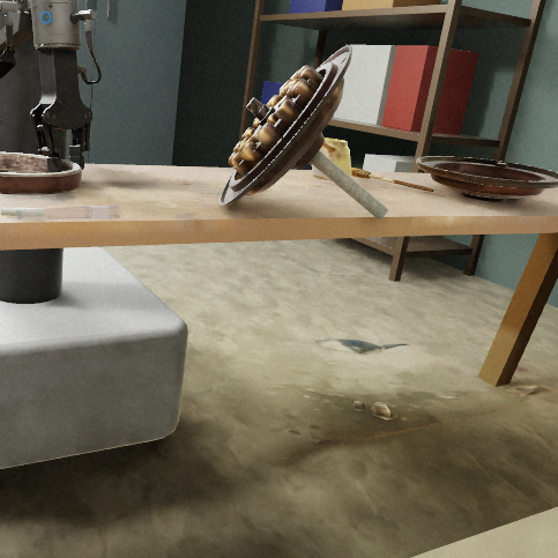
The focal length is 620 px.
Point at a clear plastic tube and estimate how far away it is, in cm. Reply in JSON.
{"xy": [94, 214], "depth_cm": 60.2}
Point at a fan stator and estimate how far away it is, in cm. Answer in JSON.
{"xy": [277, 147], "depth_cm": 63.8}
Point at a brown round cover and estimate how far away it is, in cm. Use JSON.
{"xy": [456, 170], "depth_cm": 107.3}
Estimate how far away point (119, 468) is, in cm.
106.3
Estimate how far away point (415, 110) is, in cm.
225.7
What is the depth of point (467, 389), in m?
1.487
